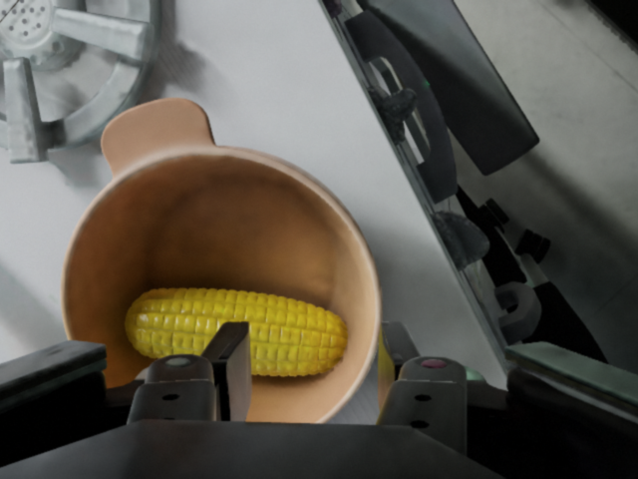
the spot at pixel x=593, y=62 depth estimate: 108.2 cm
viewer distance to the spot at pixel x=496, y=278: 73.3 cm
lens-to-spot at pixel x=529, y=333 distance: 41.7 cm
